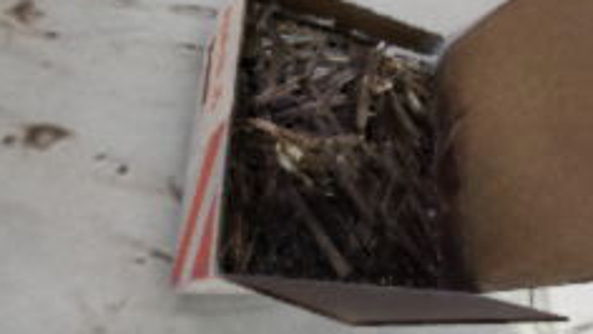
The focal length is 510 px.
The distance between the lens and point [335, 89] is 17.9cm.
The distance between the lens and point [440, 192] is 18.6cm.
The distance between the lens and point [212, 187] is 15.8cm.
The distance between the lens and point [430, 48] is 20.8cm.
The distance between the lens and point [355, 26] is 20.0cm.
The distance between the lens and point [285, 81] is 17.8cm.
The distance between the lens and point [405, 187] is 17.3cm.
